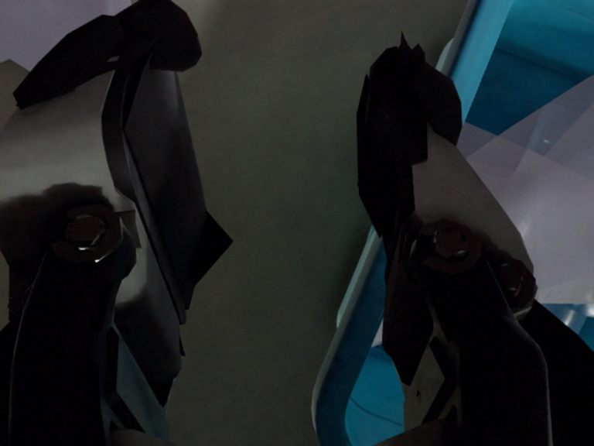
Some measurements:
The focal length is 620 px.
Is point (x=5, y=307) still farther away than 30 mm along the line the tool tip is pointing?
=> yes
Find the depth of point (x=209, y=316).
=> 304 mm
how far point (x=216, y=217) from gripper fingers
=> 175 mm
Tell me which way, left or right, the TCP should go for point (x=209, y=316).
=> left
